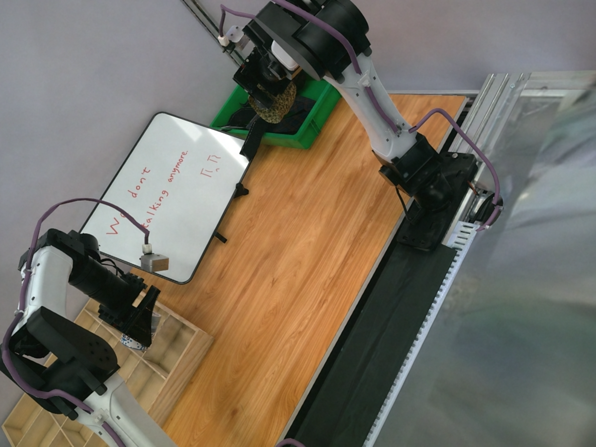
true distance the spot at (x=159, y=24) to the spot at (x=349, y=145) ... 60.9 centimeters
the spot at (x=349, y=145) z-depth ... 114.0 centimeters
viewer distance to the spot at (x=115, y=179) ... 125.1 centimeters
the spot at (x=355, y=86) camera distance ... 68.3 centimeters
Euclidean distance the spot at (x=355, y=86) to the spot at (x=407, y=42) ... 45.5 centimeters
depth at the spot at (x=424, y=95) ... 108.9 centimeters
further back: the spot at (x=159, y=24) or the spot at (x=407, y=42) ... the spot at (x=159, y=24)
